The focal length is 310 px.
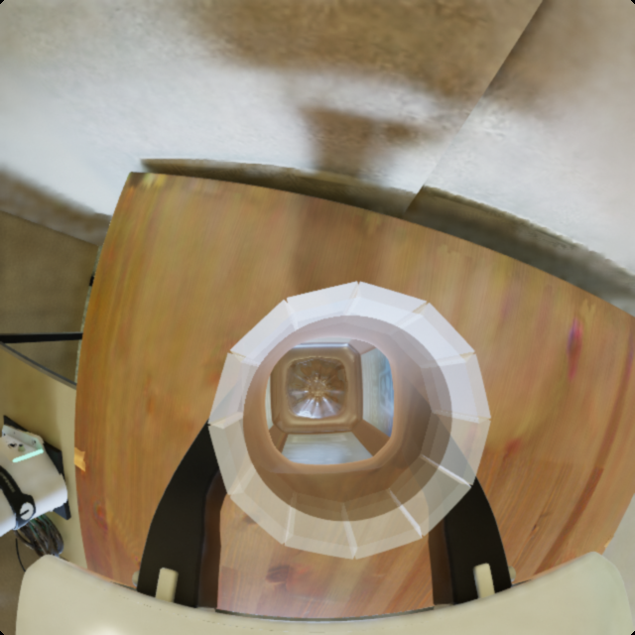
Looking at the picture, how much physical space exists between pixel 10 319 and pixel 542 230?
1.228 meters

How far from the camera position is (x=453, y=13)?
7.1 centimetres

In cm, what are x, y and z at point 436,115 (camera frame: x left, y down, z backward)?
(-6.8, -11.6, -14.2)

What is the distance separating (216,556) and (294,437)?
115 mm

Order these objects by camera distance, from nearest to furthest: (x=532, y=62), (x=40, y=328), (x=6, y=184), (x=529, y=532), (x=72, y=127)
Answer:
1. (x=532, y=62)
2. (x=72, y=127)
3. (x=529, y=532)
4. (x=6, y=184)
5. (x=40, y=328)

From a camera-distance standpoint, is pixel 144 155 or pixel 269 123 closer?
pixel 269 123

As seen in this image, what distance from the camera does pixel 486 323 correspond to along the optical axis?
234 millimetres

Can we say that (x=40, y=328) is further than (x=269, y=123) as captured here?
Yes

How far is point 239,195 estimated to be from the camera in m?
0.241

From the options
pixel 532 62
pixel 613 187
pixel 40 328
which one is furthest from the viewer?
pixel 40 328

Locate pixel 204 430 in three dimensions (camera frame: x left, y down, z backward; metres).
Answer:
(0.043, 0.043, -0.107)

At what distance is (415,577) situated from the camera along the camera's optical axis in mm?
228

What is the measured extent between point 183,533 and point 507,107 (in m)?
0.248

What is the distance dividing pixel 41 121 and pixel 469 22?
0.332 m

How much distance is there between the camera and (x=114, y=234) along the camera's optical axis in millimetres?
242

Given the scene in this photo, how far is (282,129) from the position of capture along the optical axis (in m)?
0.190

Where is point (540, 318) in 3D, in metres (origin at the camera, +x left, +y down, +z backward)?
(-0.206, 0.001, -0.233)

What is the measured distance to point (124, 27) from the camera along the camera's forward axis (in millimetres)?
86

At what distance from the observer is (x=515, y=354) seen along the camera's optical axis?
0.233 meters

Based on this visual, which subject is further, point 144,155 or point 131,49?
point 144,155

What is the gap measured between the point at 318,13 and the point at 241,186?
0.551 feet

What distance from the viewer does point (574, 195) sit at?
17.6 cm

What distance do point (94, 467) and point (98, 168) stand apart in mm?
340
